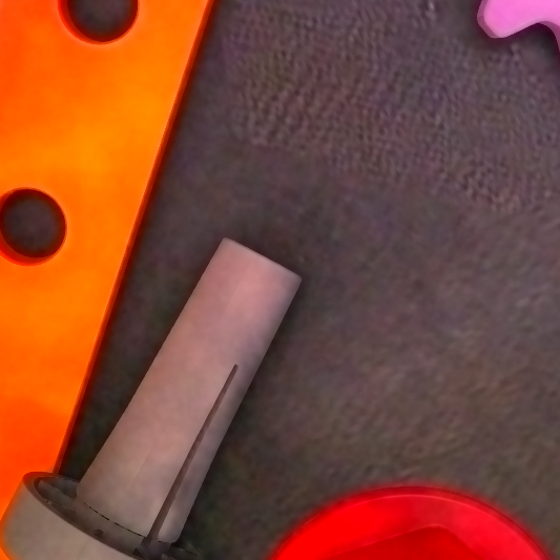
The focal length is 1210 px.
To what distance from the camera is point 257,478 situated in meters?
0.20

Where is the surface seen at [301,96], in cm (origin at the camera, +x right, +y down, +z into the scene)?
(0.3, -2.9, 18.9)

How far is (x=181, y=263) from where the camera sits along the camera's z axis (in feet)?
0.64

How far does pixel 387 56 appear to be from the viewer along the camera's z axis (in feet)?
0.61

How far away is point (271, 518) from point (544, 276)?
6.0 centimetres

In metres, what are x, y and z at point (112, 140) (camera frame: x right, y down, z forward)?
(-0.025, -0.021, 0.186)

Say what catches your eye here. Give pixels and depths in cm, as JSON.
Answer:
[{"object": "grey fastener", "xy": [102, 558], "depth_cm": 17.0}, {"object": "orange strip", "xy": [37, 335], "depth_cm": 19.2}]

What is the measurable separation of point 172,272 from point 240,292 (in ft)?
0.06

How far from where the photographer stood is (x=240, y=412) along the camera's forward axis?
0.655 feet

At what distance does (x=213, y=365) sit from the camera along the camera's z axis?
180 mm

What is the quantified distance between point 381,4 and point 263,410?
2.67 inches

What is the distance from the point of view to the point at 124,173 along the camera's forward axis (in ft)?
0.61

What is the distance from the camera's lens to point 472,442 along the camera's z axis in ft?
0.65

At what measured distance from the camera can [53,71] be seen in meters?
0.18

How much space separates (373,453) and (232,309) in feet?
0.13
